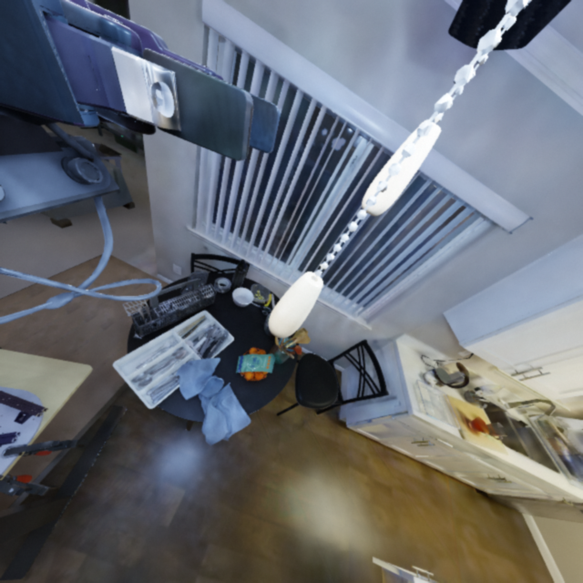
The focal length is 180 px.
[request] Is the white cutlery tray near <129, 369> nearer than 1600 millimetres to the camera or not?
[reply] yep
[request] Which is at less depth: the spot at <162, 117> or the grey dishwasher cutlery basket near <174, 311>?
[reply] spot at <162, 117>
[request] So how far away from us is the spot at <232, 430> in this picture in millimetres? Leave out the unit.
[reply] 889
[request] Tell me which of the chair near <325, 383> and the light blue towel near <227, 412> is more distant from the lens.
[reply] chair
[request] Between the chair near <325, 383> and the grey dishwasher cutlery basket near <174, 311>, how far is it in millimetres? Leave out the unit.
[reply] 1318
